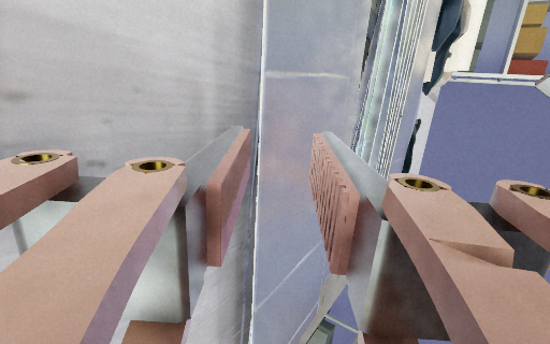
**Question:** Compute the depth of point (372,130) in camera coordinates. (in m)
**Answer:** That's 0.289 m.

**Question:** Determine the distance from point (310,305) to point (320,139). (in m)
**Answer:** It comes to 0.175 m.

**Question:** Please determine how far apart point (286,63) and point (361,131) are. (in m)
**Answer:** Estimated: 0.162 m.

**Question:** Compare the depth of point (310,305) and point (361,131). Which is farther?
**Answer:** That would be point (361,131).

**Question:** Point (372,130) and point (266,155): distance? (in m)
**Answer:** Roughly 0.200 m.

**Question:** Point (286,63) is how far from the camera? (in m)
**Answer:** Around 0.118 m.

